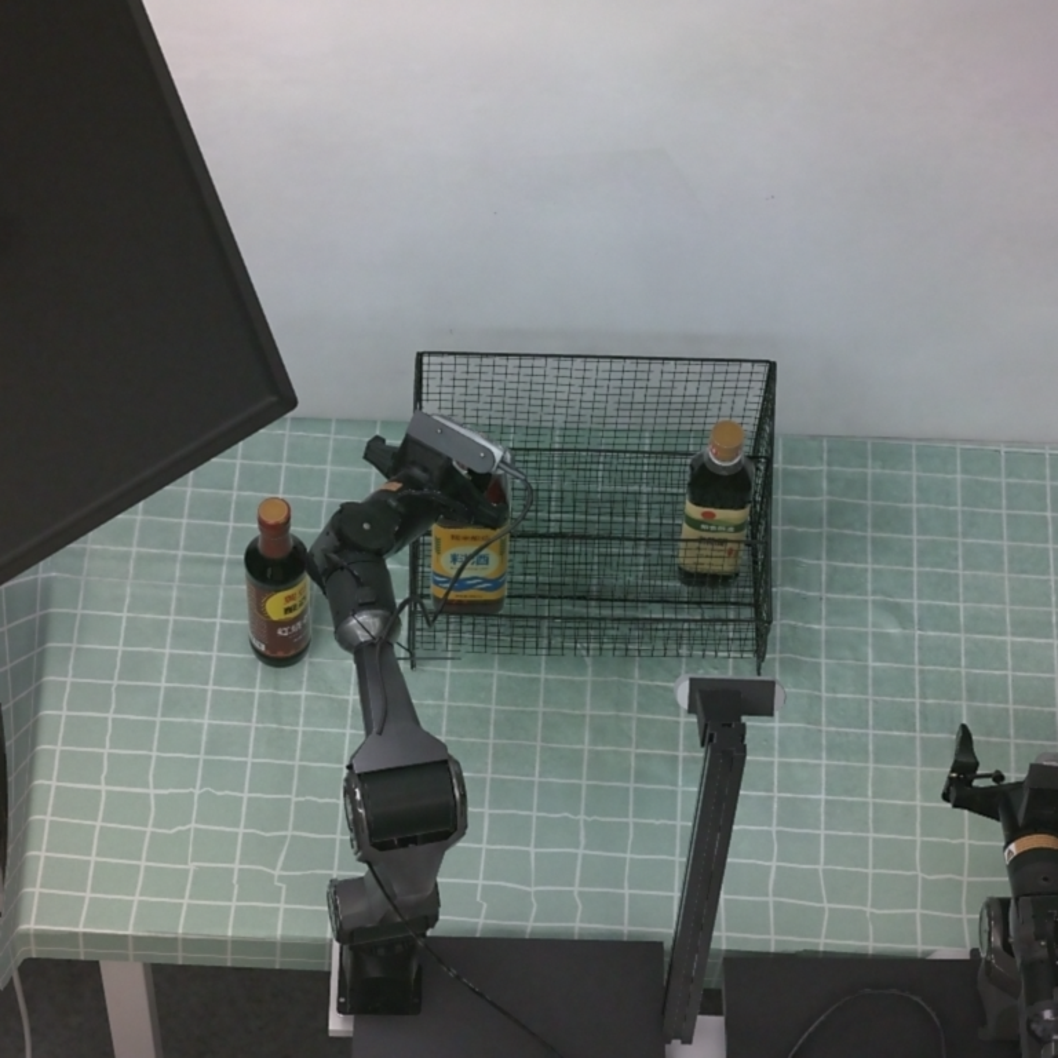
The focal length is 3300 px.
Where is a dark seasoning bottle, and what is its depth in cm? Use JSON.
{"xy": [730, 484], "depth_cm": 317.6}
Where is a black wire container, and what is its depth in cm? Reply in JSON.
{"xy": [761, 645], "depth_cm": 326.2}
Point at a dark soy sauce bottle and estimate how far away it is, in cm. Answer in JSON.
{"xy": [272, 642], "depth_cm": 326.7}
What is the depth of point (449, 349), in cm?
337.3
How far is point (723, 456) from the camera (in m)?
3.146
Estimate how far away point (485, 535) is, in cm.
311.0
